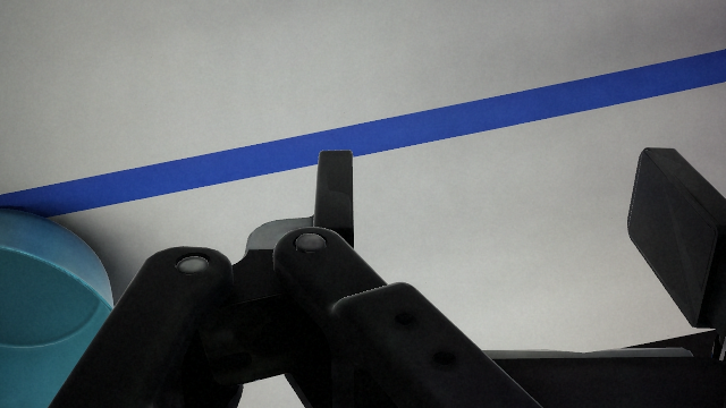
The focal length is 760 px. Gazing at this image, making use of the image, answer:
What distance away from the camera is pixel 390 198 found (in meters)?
0.520

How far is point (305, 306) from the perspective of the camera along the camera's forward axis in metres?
0.114

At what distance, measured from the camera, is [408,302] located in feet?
0.335

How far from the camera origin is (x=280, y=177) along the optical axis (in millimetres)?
500

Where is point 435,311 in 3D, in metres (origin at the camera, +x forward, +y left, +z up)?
(0.100, -0.009, -0.014)

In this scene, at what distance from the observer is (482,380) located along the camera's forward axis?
0.088 metres

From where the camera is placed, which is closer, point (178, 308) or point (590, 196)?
point (178, 308)

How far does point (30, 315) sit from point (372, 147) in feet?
0.892

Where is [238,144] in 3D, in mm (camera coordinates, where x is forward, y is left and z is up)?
(483, 78, 38)

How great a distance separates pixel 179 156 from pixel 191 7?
9.9 cm

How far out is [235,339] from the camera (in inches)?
4.72

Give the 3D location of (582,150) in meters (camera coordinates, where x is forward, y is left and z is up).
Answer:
(0.514, -0.147, 0.036)

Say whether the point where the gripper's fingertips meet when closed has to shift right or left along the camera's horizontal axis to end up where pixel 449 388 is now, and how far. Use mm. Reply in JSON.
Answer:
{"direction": "left", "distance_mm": 20}

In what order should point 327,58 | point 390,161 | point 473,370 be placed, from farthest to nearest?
point 390,161
point 327,58
point 473,370

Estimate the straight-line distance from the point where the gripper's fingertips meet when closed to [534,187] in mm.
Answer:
364

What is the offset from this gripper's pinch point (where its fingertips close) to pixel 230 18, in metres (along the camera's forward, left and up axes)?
(0.260, 0.105, 0.100)

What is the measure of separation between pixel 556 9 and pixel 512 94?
2.31 inches

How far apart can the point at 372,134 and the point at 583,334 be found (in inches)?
10.39

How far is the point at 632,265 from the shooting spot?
581 millimetres

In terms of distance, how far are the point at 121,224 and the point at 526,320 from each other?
0.314m

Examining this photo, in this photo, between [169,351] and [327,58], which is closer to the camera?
[169,351]

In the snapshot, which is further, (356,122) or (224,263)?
(356,122)

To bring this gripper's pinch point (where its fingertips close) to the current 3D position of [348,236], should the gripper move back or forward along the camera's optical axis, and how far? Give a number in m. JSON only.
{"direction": "back", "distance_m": 0.043}

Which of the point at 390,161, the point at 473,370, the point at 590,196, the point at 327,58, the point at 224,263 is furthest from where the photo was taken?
the point at 590,196

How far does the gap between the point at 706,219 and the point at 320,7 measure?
332 mm

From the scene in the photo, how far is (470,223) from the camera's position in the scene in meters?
0.540

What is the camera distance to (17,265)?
1.689ft
